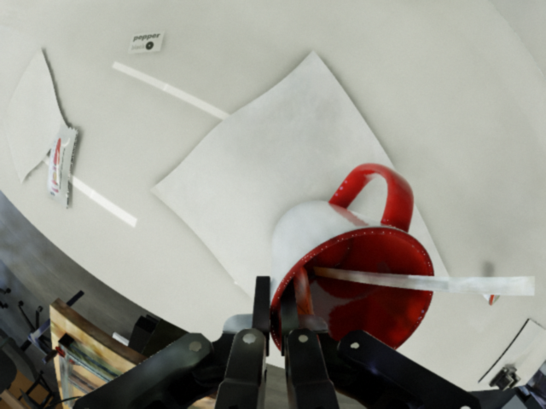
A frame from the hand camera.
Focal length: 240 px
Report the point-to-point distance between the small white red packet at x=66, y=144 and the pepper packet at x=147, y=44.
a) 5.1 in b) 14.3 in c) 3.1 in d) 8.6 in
a)
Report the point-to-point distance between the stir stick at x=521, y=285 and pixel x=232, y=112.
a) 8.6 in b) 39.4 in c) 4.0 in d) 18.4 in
a)
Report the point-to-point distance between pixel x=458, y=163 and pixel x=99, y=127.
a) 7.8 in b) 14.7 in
b)
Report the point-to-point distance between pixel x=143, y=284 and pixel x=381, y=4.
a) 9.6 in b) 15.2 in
b)
